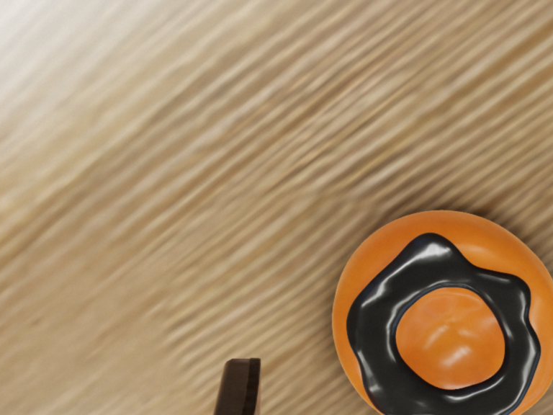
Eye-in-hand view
<question>Checking: how far is pixel [45, 178] from my camera right now?
a: 521 millimetres
b: 109 millimetres
c: 50 millimetres
d: 239 millimetres</question>
<answer>d: 239 millimetres</answer>
<question>For this image, is pixel [457, 261] less than 500 millimetres away from the camera?
a: No
b: Yes</question>
<answer>b: Yes</answer>
<question>how far away is pixel [255, 249] from the camera in this shot
a: 122 millimetres
b: 62 millimetres
c: 240 millimetres</question>
<answer>c: 240 millimetres</answer>
<question>What's the distance to pixel [366, 265] from the camera position?
a: 216 millimetres
b: 1857 millimetres
c: 443 millimetres
d: 907 millimetres</question>
<answer>a: 216 millimetres</answer>
<question>So how far away from us is pixel [318, 142] in this picture?
a: 231 millimetres
b: 116 millimetres
c: 83 millimetres
d: 164 millimetres</question>
<answer>a: 231 millimetres</answer>
